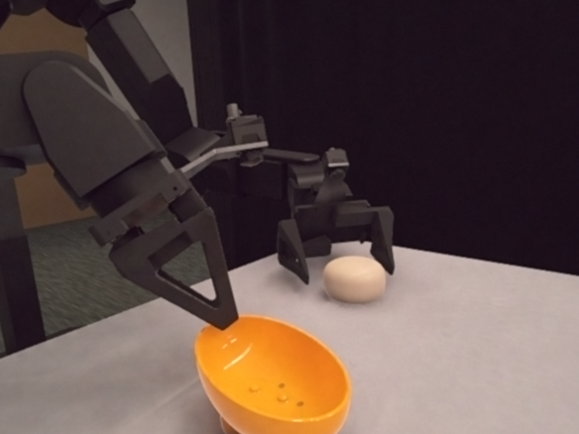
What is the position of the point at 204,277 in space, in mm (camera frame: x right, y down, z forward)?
(-450, 324, 2225)

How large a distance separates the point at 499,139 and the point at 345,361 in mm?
1214

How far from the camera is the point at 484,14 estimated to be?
129.0 cm

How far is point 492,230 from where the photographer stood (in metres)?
1.40

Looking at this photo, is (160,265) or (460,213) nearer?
(160,265)

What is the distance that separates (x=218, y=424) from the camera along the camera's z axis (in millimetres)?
279

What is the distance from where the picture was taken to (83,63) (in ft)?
0.88

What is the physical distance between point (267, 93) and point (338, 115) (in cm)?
39.2

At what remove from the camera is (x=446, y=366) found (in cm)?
33.7

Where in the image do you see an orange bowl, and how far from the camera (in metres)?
(282, 398), 0.265 metres

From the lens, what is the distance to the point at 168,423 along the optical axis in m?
0.28

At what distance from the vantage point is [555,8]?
3.814 ft

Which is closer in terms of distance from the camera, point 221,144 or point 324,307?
point 324,307

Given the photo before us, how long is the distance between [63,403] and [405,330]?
0.951ft

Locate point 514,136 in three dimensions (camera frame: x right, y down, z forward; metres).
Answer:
(0.681, -0.244, 1.308)

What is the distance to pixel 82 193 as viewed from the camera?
0.25m

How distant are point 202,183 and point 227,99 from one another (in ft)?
4.37

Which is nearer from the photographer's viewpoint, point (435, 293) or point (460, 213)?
point (435, 293)
